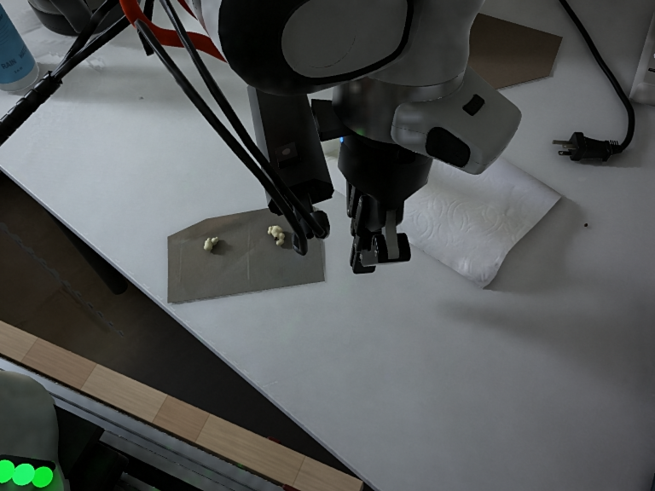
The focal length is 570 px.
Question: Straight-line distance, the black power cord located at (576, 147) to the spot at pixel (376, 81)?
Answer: 38.2 centimeters

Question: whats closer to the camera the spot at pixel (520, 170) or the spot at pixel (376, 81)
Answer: the spot at pixel (376, 81)

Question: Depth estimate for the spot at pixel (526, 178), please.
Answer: 64.7 centimeters

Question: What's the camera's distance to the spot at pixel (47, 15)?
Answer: 80.3 centimeters

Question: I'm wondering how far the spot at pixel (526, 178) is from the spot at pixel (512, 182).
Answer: 2.1 centimeters

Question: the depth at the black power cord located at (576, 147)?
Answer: 64.7 centimeters

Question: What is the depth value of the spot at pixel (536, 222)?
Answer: 59.9 centimeters

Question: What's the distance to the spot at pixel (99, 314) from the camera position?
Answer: 142.1 centimeters

